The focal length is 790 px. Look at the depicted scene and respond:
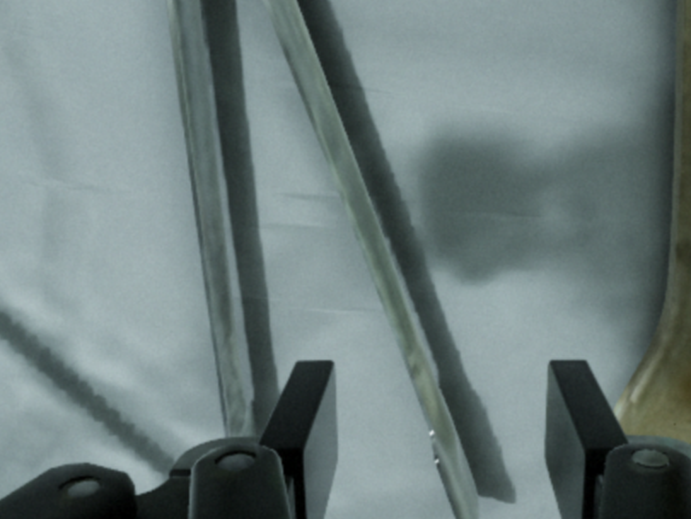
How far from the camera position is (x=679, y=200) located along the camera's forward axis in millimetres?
192

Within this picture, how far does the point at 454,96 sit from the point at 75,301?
0.125 metres

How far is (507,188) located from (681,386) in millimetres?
81

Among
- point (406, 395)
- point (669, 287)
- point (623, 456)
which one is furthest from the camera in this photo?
point (406, 395)

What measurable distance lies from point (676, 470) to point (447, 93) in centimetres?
12.0

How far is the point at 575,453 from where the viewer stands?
116mm

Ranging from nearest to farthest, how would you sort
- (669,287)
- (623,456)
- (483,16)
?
(623,456)
(483,16)
(669,287)

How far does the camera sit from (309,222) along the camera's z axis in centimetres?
21.8

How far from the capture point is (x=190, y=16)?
186 mm

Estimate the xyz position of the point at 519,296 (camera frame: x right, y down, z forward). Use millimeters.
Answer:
(50, 10, 222)

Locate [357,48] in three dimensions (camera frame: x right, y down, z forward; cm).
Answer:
(0.3, -5.0, 19.2)

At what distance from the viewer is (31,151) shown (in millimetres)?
216

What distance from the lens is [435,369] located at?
0.239m

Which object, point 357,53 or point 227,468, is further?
point 357,53

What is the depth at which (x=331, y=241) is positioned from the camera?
220mm

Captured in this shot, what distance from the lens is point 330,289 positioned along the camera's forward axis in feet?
0.748

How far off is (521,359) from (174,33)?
0.132 m

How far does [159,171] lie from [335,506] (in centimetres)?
13.1

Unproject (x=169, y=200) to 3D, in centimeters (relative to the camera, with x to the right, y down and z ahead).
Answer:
(-4.6, -1.6, 21.9)

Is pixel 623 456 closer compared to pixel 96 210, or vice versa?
pixel 623 456

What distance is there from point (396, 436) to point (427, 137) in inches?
4.04

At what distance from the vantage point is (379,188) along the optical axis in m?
0.210

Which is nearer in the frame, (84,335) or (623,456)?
(623,456)
